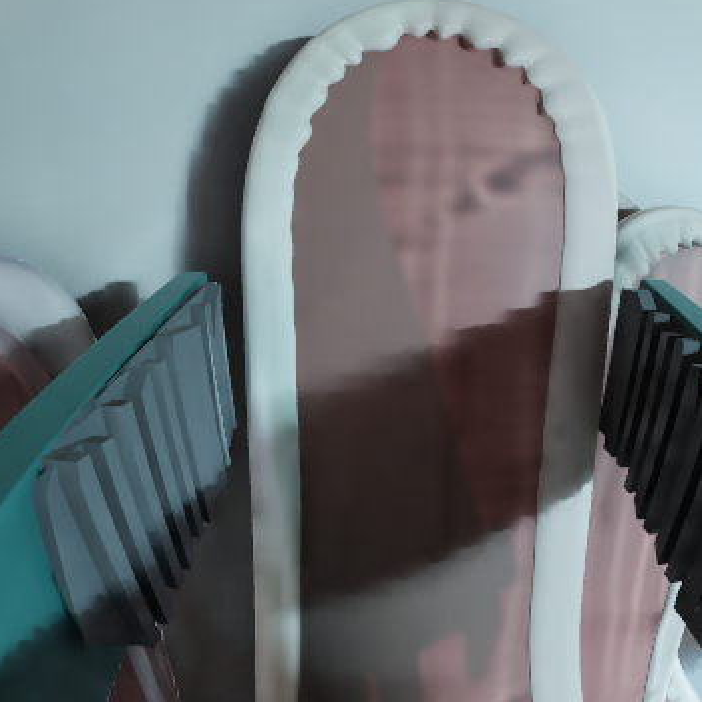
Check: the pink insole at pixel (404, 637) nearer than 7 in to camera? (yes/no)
Yes
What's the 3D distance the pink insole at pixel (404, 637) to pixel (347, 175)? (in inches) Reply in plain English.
Roughly 2.7 in in a straight line.
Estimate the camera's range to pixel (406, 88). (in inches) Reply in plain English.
3.0 in from the camera.
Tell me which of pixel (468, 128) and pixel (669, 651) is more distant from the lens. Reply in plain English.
My answer is pixel (669, 651).
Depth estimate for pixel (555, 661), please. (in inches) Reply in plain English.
Depth: 3.1 in.
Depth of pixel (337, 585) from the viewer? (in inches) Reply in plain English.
Roughly 3.2 in.
